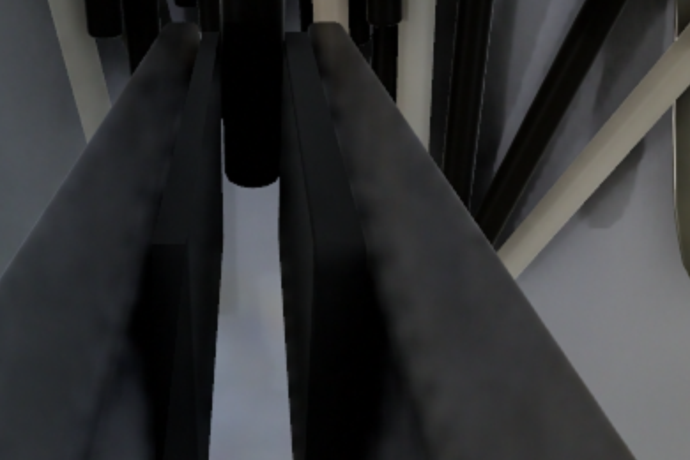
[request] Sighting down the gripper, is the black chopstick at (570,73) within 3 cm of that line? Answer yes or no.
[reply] No.
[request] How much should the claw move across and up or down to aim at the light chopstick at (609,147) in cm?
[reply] 7.2 to the right / 2.2 down
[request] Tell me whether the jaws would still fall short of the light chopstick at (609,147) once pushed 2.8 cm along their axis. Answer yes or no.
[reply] Yes.
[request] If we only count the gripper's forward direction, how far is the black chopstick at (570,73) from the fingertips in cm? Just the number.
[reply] 5.3
